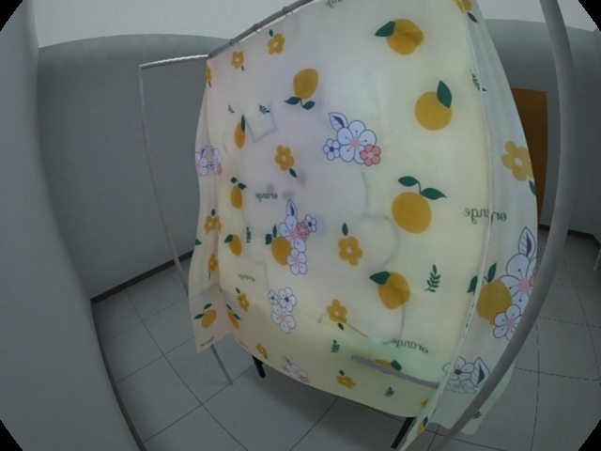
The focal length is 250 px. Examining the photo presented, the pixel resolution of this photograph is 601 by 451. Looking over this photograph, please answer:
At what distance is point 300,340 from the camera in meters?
0.77

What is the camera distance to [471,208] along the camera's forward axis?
1.328 ft

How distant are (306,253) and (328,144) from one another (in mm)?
318

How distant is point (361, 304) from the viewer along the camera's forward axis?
0.61 meters

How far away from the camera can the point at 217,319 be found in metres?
1.13

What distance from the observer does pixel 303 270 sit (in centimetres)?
74.3

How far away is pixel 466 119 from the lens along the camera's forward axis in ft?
1.25

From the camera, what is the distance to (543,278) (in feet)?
0.56

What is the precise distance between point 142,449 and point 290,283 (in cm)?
130.8

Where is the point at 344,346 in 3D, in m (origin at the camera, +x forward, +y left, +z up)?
(0.662, -0.129, -0.357)

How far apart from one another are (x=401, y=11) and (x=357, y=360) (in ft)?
3.04

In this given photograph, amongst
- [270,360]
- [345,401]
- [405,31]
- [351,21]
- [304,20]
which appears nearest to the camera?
[405,31]

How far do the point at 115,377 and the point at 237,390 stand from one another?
102.9 centimetres

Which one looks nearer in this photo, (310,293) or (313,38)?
(313,38)

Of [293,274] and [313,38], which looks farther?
[293,274]

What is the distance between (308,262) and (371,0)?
0.73m

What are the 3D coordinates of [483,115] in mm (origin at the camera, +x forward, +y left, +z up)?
(368, -371, 224)

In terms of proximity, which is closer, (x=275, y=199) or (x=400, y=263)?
(x=400, y=263)

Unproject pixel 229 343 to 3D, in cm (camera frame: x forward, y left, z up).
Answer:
(166.4, 53.5, -89.0)

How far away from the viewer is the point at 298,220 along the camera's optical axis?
71.6 centimetres

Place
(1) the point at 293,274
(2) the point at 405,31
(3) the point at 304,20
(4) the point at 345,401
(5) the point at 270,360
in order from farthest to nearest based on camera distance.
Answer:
(4) the point at 345,401
(5) the point at 270,360
(1) the point at 293,274
(3) the point at 304,20
(2) the point at 405,31

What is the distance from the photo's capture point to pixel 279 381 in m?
1.31

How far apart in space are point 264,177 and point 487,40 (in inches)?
28.34
